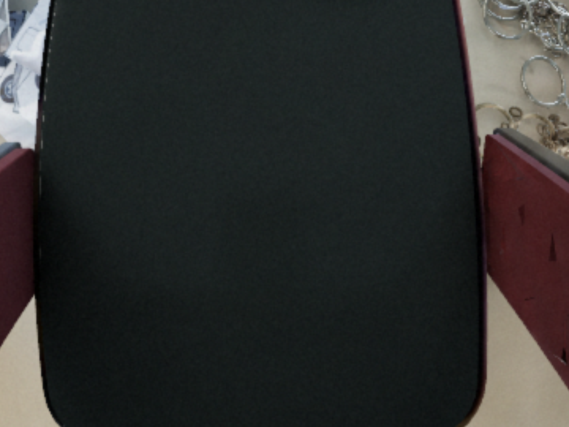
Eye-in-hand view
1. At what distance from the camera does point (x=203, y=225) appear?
about 6.9 centimetres
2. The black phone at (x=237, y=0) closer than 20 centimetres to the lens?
yes
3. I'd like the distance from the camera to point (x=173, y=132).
about 7.0 centimetres
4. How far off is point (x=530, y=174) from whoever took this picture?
about 5.8 centimetres
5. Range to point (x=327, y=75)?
about 7.1 centimetres
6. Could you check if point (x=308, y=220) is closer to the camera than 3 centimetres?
no
